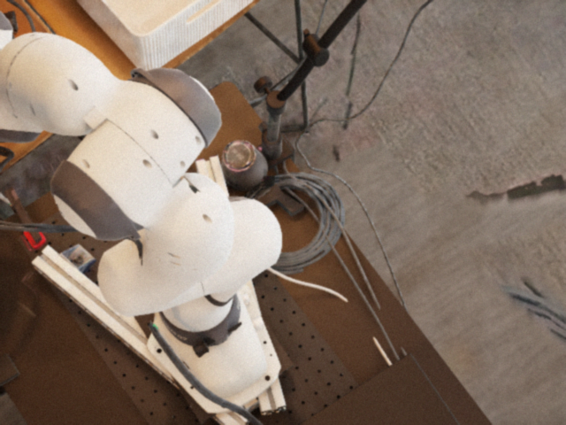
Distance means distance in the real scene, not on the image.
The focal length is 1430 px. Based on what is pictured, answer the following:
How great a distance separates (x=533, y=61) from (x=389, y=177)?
44.4 centimetres

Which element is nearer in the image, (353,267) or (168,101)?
(168,101)

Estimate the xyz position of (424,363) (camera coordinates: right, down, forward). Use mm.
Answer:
(226, 242, 2287)

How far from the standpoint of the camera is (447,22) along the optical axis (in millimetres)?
3308

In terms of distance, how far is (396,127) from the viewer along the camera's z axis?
322.0 centimetres

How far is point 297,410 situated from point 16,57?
0.84m

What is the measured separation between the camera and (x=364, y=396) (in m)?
2.15

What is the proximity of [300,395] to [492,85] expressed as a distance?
1.24 metres

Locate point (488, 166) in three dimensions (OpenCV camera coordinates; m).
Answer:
(0.460, -0.102, 3.192)

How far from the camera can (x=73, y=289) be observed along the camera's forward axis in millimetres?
2269

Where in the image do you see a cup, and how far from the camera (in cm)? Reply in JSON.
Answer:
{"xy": [240, 163], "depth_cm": 231.3}

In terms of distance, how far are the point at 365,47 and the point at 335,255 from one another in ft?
3.44

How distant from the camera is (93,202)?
5.159ft

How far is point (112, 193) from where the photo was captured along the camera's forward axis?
157.9 cm

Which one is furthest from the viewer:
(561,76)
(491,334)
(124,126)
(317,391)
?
(561,76)

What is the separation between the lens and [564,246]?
313.4cm

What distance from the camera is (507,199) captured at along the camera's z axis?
316.7 centimetres

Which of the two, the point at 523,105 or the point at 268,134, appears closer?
the point at 268,134
